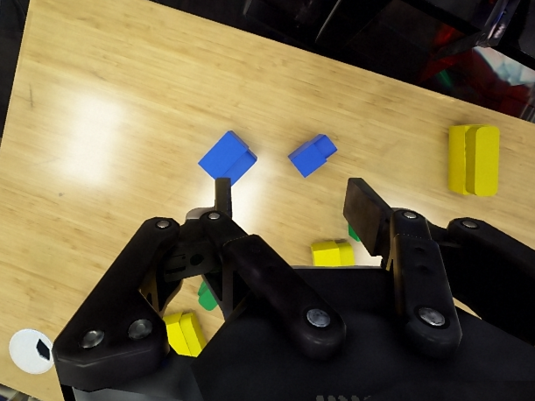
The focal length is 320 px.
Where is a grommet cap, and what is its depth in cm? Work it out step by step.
Position in the image: (22, 355)
Edge pixels: (15, 335), (48, 368)
Span in the image = sqrt((48 - 15)**2 + (368 - 335)**2) = 47 px
Physical span ~ 8.9 cm
Distance from the camera = focal length * physical span / span in the image = 320 * 8.9 / 47 = 60.6 cm
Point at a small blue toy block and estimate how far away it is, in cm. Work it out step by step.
Position in the image: (311, 162)
Edge pixels: (296, 167), (330, 140)
Span in the image = sqrt((330 - 296)**2 + (167 - 140)**2) = 43 px
Physical span ~ 5.9 cm
Distance from the camera = focal length * physical span / span in the image = 320 * 5.9 / 43 = 43.9 cm
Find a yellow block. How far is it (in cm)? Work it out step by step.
Position in the image: (481, 177)
Edge pixels: (472, 194), (474, 124)
Span in the image = sqrt((474 - 472)**2 + (194 - 124)**2) = 70 px
Physical span ~ 9.4 cm
Distance from the camera = focal length * physical span / span in the image = 320 * 9.4 / 70 = 43.0 cm
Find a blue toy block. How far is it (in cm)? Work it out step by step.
Position in the image: (229, 165)
Edge pixels: (211, 176), (245, 143)
Span in the image = sqrt((245 - 211)**2 + (176 - 143)**2) = 47 px
Physical span ~ 7.2 cm
Distance from the camera = focal length * physical span / span in the image = 320 * 7.2 / 47 = 49.0 cm
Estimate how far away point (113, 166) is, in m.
0.54
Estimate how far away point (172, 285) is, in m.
0.12
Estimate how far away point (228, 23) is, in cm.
122.3
